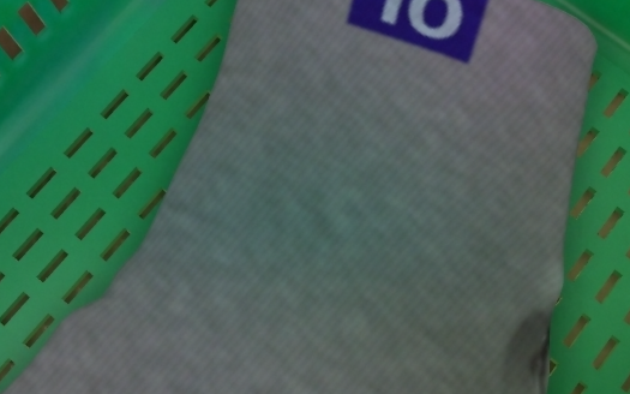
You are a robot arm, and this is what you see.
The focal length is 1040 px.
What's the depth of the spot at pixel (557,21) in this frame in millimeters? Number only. 229
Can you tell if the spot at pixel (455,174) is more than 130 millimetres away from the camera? Yes
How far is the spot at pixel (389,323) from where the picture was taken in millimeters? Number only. 217
